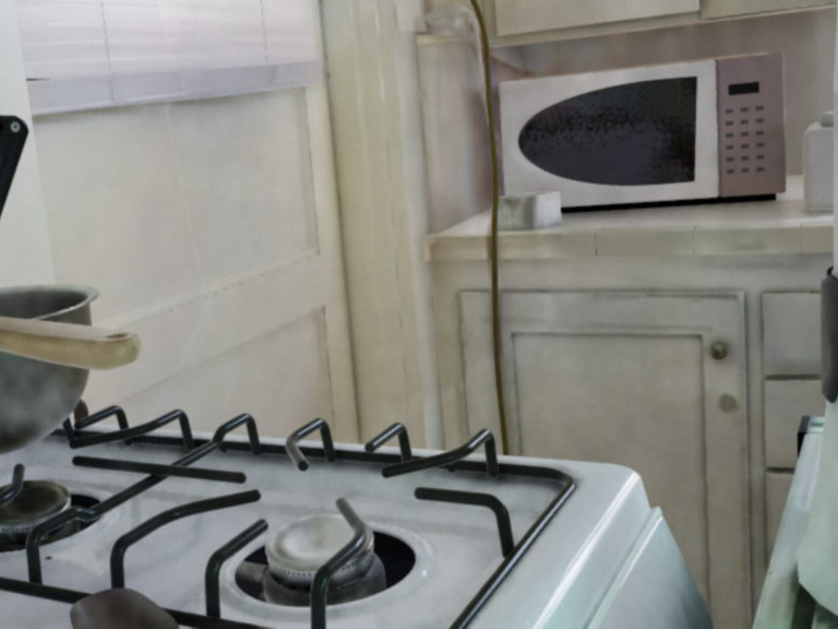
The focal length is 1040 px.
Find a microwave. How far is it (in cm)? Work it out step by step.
Position in the image: (545, 126)
Endpoints: (501, 143), (785, 125)
Size in pixels = sqrt((785 - 501)^2 + (143 - 125)^2) = 285 px
Actual size ≈ 48.4 cm
Depth = focal length * actual size / size in pixels = 1040 * 48.4 / 285 = 176.6 cm
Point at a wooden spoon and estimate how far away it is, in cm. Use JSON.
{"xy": [84, 351], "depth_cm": 39.8}
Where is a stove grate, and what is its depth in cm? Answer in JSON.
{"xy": [208, 446], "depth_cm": 67.5}
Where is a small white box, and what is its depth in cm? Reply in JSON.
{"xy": [518, 205], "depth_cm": 180.4}
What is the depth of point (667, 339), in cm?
170.4
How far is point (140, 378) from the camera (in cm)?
138.1
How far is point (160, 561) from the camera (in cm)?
61.5
